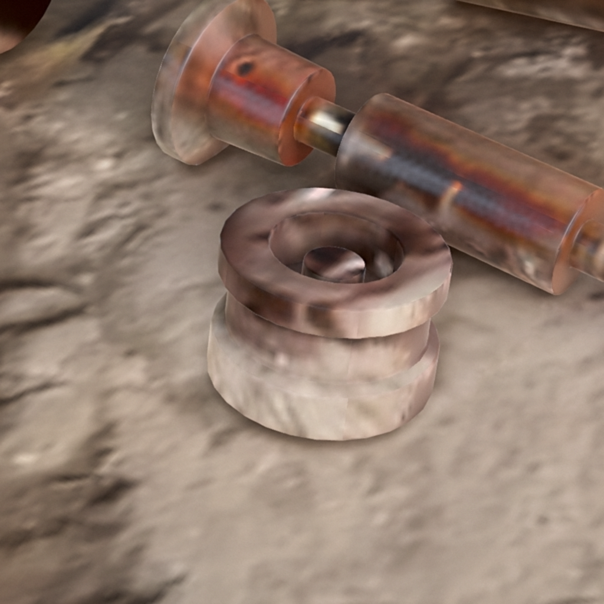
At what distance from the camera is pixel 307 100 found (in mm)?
1033

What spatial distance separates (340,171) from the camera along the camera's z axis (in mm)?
1011

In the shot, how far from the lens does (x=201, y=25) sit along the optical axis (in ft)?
3.36

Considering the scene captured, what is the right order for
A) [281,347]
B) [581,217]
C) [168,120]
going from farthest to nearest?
1. [168,120]
2. [581,217]
3. [281,347]

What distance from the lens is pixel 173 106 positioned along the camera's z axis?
40.43 inches

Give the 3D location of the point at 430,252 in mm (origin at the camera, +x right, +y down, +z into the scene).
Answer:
(56, -22, 920)

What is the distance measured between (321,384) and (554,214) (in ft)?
0.48

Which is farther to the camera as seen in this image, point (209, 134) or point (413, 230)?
point (209, 134)

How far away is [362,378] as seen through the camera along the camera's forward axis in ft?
2.96

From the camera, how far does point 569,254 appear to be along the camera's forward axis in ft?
3.20

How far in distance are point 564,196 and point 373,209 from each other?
0.299ft

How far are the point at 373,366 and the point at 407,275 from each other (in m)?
0.04

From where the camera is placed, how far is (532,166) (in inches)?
38.66

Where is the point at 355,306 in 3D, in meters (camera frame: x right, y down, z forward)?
(0.022, 0.002, 0.875)

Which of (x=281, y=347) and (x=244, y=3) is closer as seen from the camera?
(x=281, y=347)

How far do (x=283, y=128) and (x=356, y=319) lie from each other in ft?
0.58

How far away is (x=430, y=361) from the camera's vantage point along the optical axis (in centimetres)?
92.6
